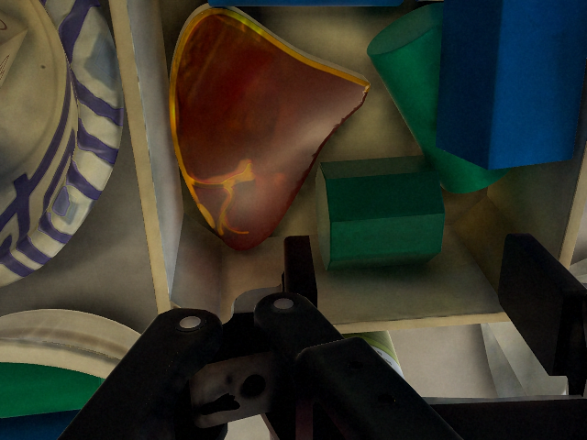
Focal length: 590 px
[request] Is the green block at (407, 216) more than 2 cm in width? Yes or no?
[reply] Yes.
[request] Grasp planning: width of the reddish-brown toy? A rough figure will do.
[reply] 6 cm.
[request] Taking depth into account, what's the distance between the green block at (407, 216) and the reddish-brown toy at (241, 91)? A rough figure will do.
[reply] 7 cm.
